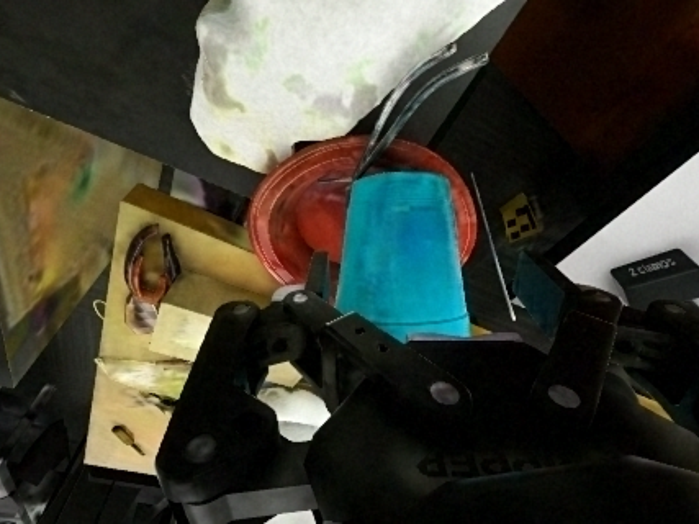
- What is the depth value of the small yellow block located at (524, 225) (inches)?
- About 47 inches.
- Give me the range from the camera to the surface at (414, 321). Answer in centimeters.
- Maybe 18 centimeters.
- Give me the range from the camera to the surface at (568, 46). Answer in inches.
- About 34 inches.
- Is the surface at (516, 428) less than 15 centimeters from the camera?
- Yes
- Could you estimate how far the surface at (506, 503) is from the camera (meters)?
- Roughly 0.04 meters from the viewpoint.
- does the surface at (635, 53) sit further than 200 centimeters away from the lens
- No
